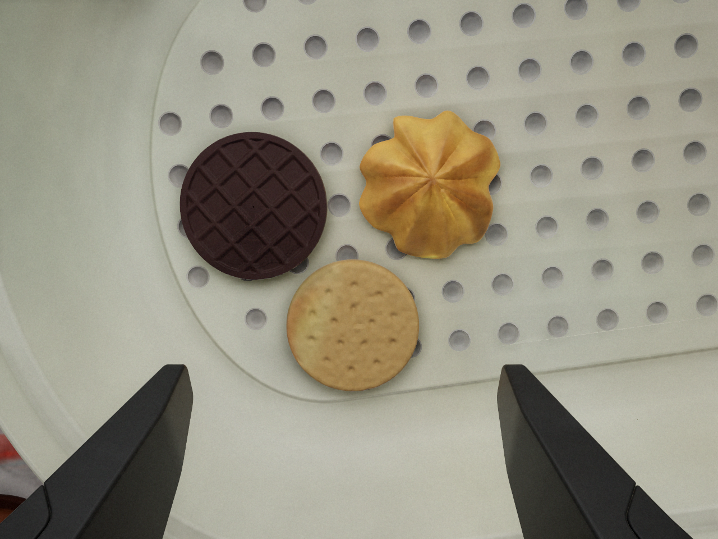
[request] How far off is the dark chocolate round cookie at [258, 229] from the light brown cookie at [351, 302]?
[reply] 1.4 inches
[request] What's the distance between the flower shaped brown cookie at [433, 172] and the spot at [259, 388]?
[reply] 3.5 inches
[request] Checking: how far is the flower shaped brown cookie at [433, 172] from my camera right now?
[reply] 7.0 inches
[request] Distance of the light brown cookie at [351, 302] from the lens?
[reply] 7.4 inches
